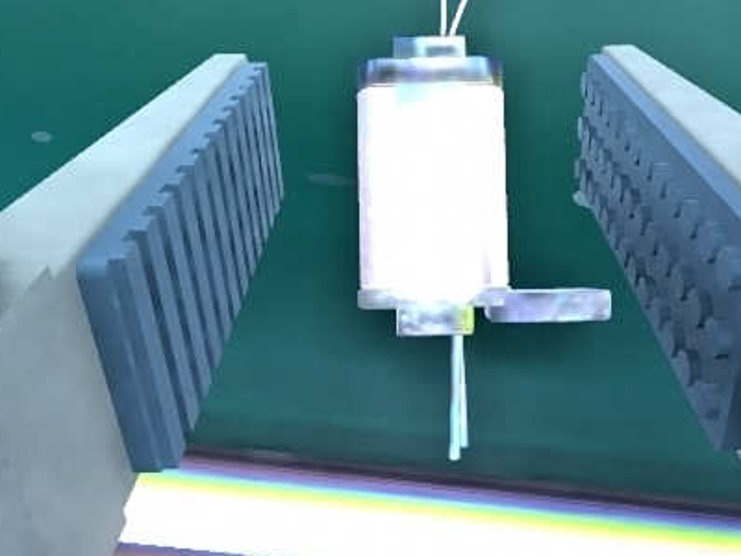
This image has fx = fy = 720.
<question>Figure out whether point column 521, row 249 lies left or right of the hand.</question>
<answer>Right</answer>
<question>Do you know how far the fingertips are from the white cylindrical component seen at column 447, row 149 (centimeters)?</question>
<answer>Approx. 1.7 cm</answer>
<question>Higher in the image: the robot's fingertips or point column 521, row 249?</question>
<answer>The robot's fingertips</answer>
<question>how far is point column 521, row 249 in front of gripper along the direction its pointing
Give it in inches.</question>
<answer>Approx. 0.9 in</answer>
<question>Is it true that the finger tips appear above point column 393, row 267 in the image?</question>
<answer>Yes</answer>
